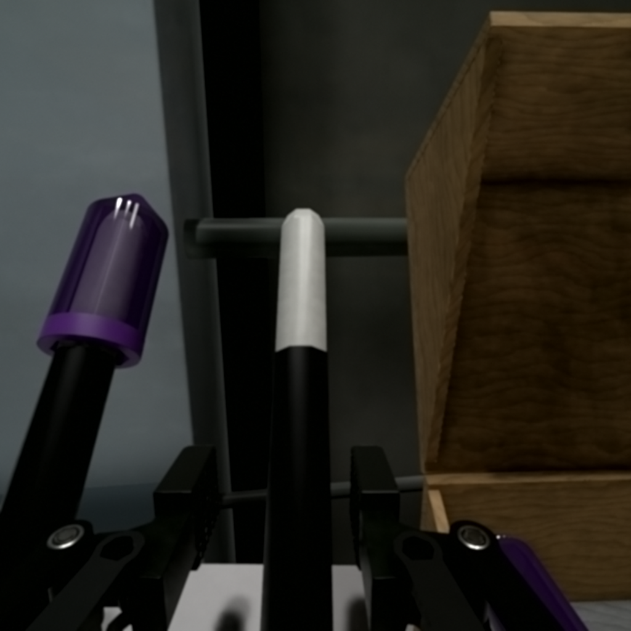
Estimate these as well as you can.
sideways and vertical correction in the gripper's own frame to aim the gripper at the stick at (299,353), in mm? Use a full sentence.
The in-plane displacement from the gripper axis to the stick at (299,353) amounts to 3 mm right and 25 mm up.

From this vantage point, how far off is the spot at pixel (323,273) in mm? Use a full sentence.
The scene depth at the spot at pixel (323,273) is 123 mm.

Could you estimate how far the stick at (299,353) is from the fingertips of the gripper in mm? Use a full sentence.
Measured at the fingertips, my distance to the stick at (299,353) is 35 mm.

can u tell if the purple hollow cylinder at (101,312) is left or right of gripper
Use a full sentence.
Compared with the jaws, the purple hollow cylinder at (101,312) is off to the left.

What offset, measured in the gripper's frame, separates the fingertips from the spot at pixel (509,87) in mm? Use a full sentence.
The hand-frame displacement from the fingertips to the spot at pixel (509,87) is 73 mm right, 107 mm up and 63 mm forward.

